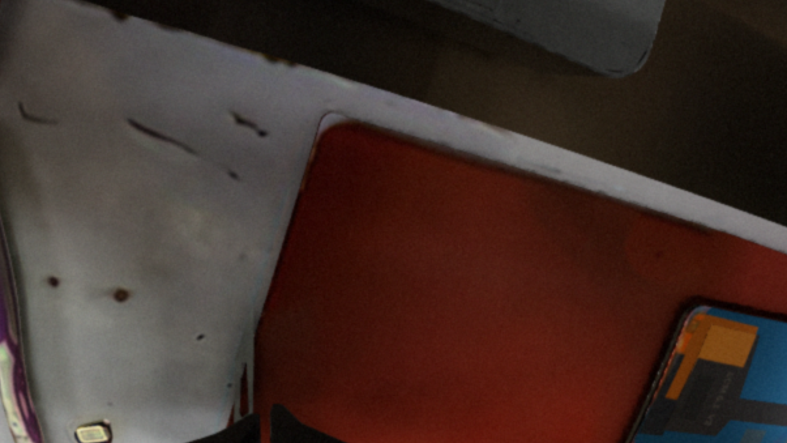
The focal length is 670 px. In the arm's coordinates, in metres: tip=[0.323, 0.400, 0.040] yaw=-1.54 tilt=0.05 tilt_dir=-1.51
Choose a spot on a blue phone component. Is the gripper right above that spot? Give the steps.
Blue phone component: at (766, 403)
Spot straight below the gripper: (266, 395)
Offset right in the image ≈ 0.194 m
Offset up in the image ≈ -0.024 m
Image right, in the arm's axes = (cos(yaw), sin(yaw)) = (cos(-1.54), sin(-1.54)) = (0.031, -1.000)
Image up, in the arm's axes = (-sin(yaw), cos(yaw)) = (1.000, 0.031)
Move = offset right · image right + offset up · image up = 0.194 · (0.031, -1.000) + (-0.024) · (1.000, 0.031) = (-0.018, -0.195) m
Goal = tip + move = (0.323, 0.400) + (-0.018, -0.195) = (0.305, 0.205) m
Distance to move = √((-0.018)² + (-0.195)²) = 0.196 m
Lined up (within 0.02 m)? 0.196 ≥ 0.02, so no
